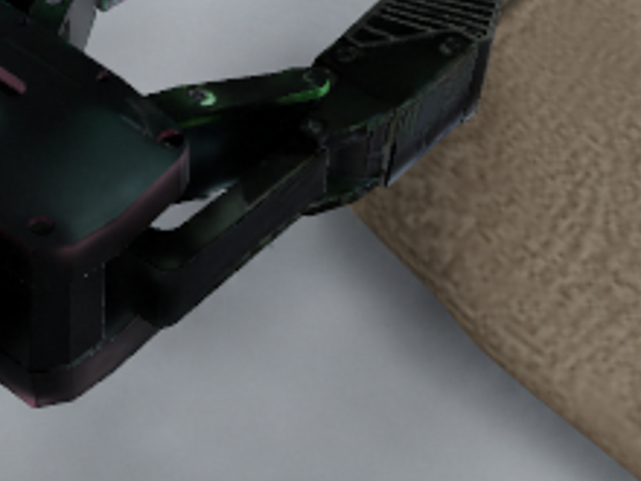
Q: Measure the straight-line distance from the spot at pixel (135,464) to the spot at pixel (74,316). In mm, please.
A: 100 mm or so.
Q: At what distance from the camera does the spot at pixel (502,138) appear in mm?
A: 506 mm, roughly.
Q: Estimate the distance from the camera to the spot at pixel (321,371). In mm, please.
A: I'd estimate 507 mm.
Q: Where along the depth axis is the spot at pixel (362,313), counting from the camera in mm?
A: The spot at pixel (362,313) sits about 512 mm away.
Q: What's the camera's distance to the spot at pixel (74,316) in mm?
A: Around 412 mm.
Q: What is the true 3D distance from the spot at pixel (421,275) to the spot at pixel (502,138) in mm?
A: It's about 42 mm.
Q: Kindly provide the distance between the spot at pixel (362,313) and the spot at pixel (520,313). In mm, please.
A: It comes to 46 mm.
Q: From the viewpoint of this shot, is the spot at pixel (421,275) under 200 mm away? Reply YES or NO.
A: NO
